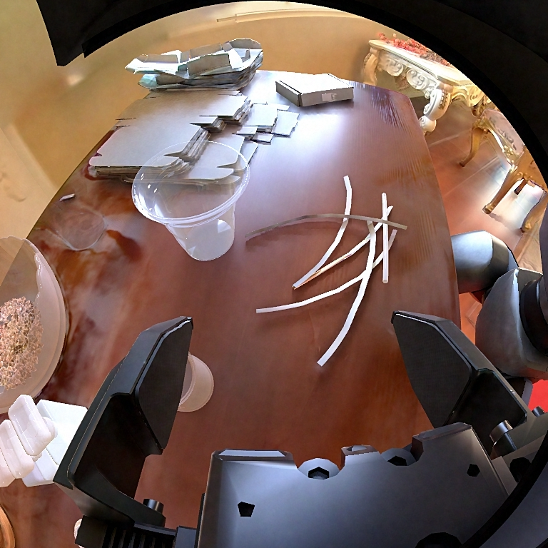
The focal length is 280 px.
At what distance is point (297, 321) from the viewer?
245 millimetres

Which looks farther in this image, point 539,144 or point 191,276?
point 191,276

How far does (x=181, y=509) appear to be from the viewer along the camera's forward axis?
0.528 feet

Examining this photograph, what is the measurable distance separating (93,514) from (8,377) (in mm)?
297

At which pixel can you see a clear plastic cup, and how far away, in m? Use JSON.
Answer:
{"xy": [165, 186], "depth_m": 0.236}

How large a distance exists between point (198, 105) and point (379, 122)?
31.6 cm

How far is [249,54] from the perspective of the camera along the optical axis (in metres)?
0.450

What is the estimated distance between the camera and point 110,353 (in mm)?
226

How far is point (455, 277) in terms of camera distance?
266mm

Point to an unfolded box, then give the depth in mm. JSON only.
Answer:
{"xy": [198, 63], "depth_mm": 372}

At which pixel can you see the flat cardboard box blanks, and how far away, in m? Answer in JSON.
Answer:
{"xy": [160, 120], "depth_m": 0.368}

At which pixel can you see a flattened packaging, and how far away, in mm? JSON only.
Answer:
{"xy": [221, 87], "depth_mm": 425}

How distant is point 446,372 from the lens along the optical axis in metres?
0.067

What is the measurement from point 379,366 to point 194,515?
20.8 centimetres

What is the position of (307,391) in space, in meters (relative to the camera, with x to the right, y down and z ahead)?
(0.028, 0.098, 0.215)

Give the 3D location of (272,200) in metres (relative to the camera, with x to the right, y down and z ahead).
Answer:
(-0.002, -0.086, 0.315)

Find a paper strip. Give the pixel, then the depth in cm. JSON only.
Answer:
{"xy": [340, 216], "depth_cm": 29.6}

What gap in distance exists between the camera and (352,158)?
358 millimetres

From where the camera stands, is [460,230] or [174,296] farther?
[460,230]

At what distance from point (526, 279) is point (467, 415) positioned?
11.93 inches

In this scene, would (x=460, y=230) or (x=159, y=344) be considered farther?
(x=460, y=230)

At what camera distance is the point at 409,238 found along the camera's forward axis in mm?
291
